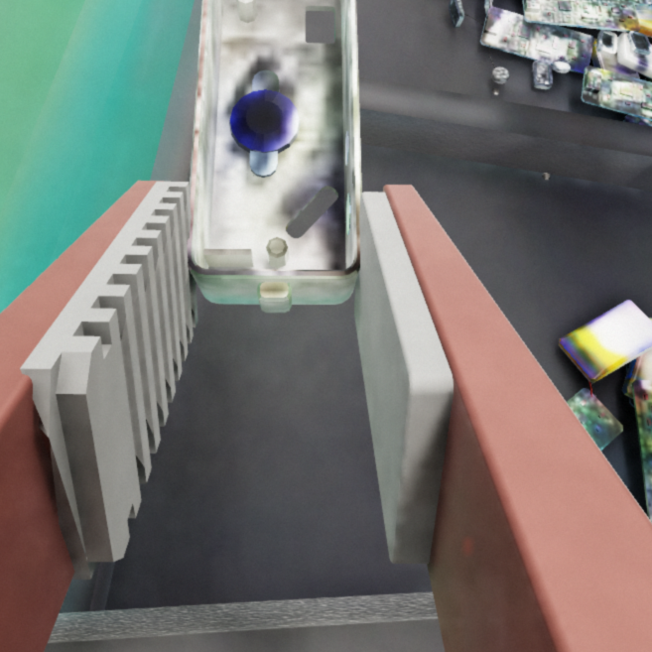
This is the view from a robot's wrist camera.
[INFO] lens-to-housing at (276, 139) distance: 92 millimeters
[INFO] the point at (18, 474) ↔ the housing at (276, 139) distance: 67 millimeters
[INFO] camera-to-point at (18, 474) distance: 39 millimeters
[INFO] the point at (348, 281) depth value: 78 millimeters
[INFO] the point at (447, 73) observed depth: 256 millimeters
[INFO] distance the point at (561, 283) to the point at (262, 105): 175 millimeters
[INFO] the point at (587, 383) distance to camera: 225 millimeters
